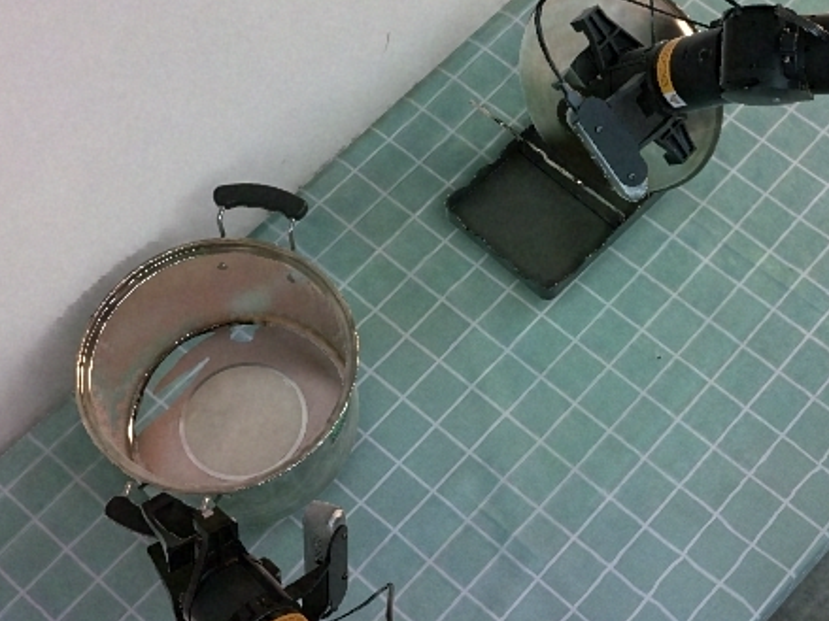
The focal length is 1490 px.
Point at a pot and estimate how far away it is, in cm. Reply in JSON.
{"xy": [208, 440], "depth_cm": 129.7}
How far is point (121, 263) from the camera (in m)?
1.278
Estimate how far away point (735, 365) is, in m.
1.338
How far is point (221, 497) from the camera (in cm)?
115.9
